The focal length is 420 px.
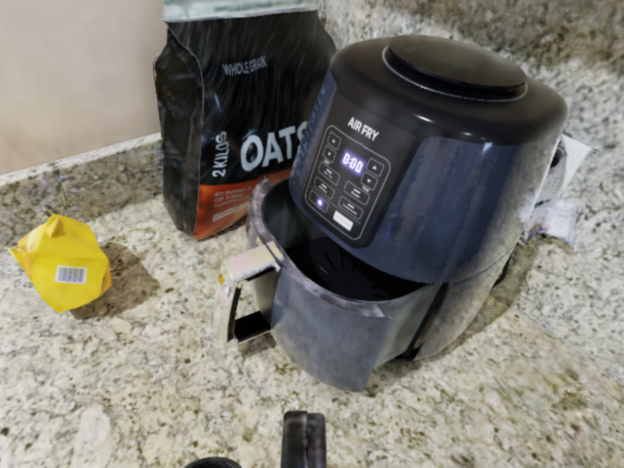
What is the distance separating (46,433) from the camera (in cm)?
41.6

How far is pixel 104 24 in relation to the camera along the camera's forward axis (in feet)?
1.722

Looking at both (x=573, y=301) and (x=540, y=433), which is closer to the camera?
(x=540, y=433)

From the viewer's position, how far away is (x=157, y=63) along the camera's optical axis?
0.530 m

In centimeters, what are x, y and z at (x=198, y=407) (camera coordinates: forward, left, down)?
(45.8, 12.4, 18.9)

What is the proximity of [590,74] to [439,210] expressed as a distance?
0.860 feet

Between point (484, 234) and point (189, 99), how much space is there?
41.5 centimetres

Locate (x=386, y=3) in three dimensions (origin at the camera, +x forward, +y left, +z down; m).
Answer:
(0.590, -0.105, -0.324)

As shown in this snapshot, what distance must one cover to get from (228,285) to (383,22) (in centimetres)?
44.7

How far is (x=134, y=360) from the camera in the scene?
48.8cm

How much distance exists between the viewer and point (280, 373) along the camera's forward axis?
1.649 ft

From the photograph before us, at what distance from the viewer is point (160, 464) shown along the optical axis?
1.347ft

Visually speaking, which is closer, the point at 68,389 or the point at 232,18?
the point at 68,389

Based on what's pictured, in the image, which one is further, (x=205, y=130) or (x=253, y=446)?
(x=205, y=130)

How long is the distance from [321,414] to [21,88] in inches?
22.13

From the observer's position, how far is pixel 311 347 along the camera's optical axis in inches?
16.76

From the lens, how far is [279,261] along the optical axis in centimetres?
40.4
